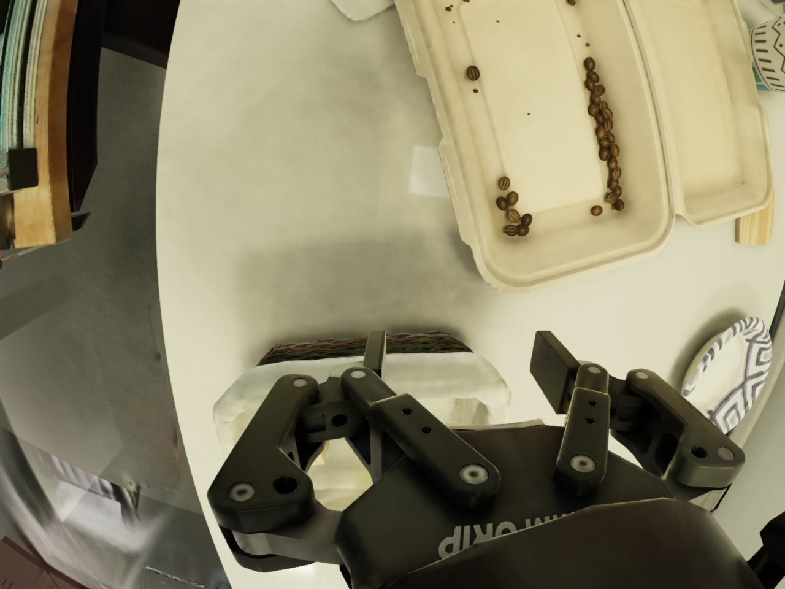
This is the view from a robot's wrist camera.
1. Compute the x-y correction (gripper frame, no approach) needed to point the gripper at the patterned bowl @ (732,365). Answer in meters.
0.357 m to the right, then 0.093 m down
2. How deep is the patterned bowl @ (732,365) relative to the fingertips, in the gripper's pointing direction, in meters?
0.105 m
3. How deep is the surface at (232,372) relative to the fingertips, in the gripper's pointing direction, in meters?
0.104 m
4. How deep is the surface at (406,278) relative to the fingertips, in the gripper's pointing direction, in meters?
0.103 m
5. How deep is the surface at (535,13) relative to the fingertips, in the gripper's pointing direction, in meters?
0.097 m
